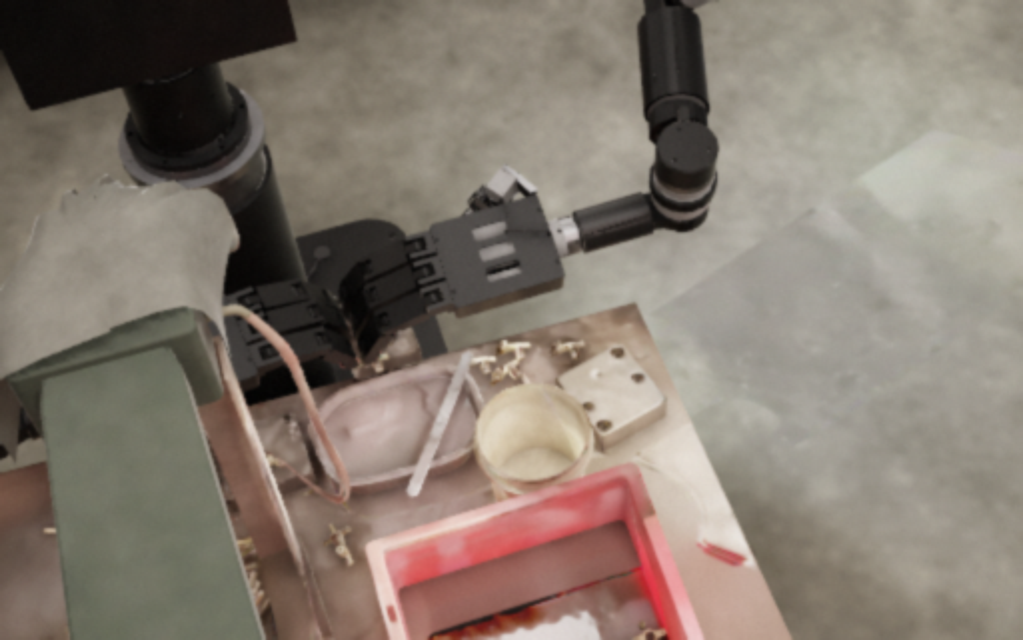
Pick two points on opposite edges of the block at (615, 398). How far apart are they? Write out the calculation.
Actual size ≈ 10.5 cm
Opposite edges: (589, 359), (637, 431)
Size in pixels = √((637 - 589)² + (431 - 359)²) = 87 px
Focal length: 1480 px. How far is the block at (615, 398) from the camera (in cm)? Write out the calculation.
Depth = focal length × actual size / size in pixels = 1480 × 10.5 / 87 = 178.6 cm
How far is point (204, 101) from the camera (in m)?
1.687
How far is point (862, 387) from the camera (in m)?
2.727
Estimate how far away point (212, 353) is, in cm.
132.4
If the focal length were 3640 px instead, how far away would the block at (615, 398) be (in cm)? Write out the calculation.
Depth = focal length × actual size / size in pixels = 3640 × 10.5 / 87 = 439.3 cm
